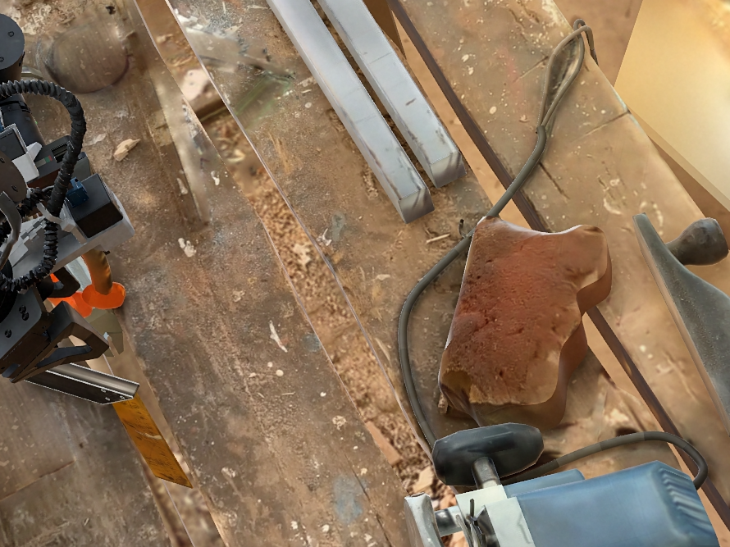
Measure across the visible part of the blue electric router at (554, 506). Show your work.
Real size ≈ 22.7 cm
Edges: (403, 506), (703, 506)
Size in the image = 703 - 403 = 300 px
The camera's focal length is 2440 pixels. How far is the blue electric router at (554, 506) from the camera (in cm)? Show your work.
Depth = focal length × real size / size in the image = 2440 × 22.7 / 300 = 184.6 cm
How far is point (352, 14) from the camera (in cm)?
219.0
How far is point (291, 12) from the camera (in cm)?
220.7
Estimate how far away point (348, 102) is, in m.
2.143
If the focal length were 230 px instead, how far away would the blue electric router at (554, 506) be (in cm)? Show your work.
Depth = focal length × real size / size in the image = 230 × 22.7 / 300 = 17.4 cm
